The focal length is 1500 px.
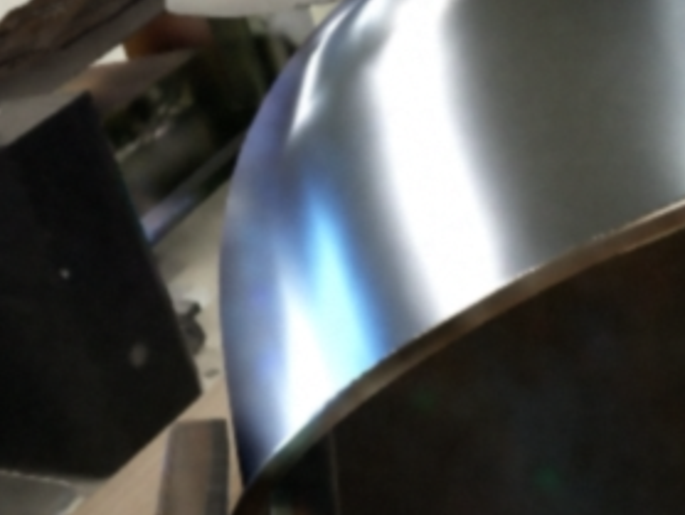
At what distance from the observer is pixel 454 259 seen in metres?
0.13

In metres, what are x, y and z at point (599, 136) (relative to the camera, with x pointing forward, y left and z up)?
(0.124, -0.021, 0.010)

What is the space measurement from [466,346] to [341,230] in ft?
0.29

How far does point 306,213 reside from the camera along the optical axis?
0.14 m

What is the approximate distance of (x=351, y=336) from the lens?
13.4cm

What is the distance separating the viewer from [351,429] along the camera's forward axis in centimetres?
20.6

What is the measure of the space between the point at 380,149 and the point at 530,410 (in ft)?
0.31

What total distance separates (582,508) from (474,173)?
0.337 ft

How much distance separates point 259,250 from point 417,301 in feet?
0.09

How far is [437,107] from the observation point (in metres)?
0.13

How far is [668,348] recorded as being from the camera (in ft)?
0.74

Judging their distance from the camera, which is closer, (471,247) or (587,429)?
(471,247)

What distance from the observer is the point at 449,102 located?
0.436ft

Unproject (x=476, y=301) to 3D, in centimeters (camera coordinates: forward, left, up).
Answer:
(12.1, -1.1, -0.4)

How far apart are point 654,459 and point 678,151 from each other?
0.360 feet

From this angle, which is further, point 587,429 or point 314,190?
point 587,429

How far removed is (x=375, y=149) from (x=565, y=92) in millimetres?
19

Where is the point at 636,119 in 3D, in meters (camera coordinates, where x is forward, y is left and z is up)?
(0.123, -0.024, 0.011)

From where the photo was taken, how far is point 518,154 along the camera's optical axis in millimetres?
127

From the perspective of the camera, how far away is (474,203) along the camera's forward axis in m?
0.13
